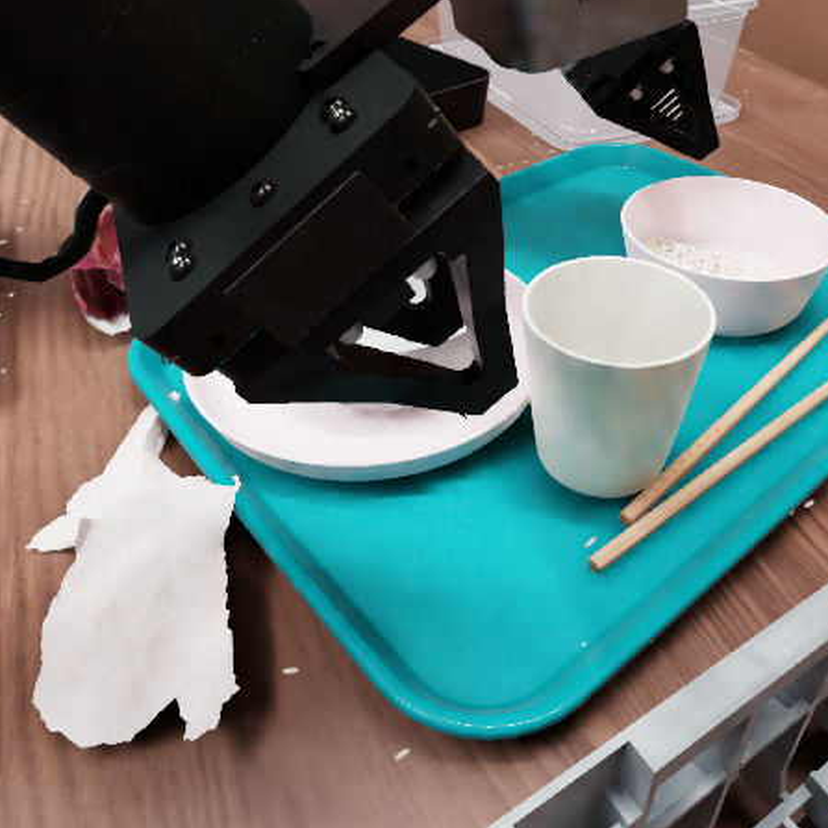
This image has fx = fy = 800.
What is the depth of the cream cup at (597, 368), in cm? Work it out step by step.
True size ≈ 10.1 cm
Endpoints: (557, 479), (638, 259)
Size in the image = √((638 - 557)² + (479 - 259)²) = 234 px
Depth = focal length × true size / size in the image = 800 × 10.1 / 234 = 34.5 cm
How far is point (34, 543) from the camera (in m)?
0.334
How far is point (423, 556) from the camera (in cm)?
32.3
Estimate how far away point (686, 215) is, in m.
0.506
